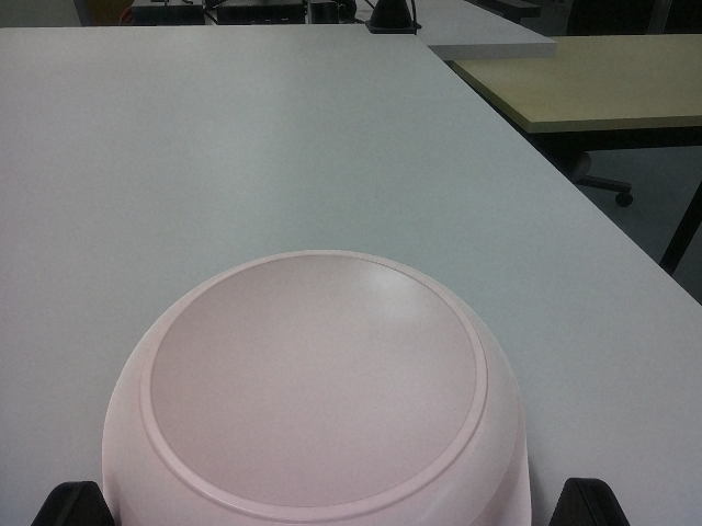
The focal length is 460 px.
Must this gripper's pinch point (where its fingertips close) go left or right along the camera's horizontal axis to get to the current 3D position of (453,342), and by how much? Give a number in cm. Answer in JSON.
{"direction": "right", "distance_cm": 2.8}

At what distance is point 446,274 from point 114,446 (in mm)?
151

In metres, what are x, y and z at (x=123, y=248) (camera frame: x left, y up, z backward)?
(0.110, 0.007, -0.224)

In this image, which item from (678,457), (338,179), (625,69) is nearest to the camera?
(678,457)

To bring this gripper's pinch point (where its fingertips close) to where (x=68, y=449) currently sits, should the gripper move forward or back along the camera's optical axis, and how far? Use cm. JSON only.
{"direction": "forward", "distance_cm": 3.8}

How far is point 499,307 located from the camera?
0.192 metres

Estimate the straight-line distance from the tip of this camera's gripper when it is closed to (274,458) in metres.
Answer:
0.018

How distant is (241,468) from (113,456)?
0.029m

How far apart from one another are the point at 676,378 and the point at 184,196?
246 millimetres

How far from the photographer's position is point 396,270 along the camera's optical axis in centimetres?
13.3

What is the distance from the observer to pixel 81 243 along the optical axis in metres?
0.227

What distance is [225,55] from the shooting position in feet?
1.742

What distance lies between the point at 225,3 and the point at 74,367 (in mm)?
735

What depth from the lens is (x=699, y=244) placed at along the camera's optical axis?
5.178ft

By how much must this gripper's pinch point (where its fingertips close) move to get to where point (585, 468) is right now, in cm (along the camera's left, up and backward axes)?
(-7.3, -2.0, -3.5)

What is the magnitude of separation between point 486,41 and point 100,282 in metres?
0.759

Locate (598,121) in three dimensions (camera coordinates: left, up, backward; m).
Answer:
(-0.291, 0.167, -0.546)

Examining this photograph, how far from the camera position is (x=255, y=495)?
0.082 meters

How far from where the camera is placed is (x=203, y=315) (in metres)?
0.118

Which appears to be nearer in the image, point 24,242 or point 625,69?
point 24,242

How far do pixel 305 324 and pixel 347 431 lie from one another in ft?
0.104

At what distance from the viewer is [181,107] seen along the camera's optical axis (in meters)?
0.386

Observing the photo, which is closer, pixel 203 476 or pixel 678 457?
pixel 203 476

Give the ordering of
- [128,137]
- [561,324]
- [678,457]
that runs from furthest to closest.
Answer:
1. [128,137]
2. [561,324]
3. [678,457]

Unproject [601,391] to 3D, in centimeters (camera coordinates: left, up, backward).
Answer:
(-8.6, -4.4, -15.9)

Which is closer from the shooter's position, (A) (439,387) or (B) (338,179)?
(A) (439,387)

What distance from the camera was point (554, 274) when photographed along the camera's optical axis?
0.210 meters
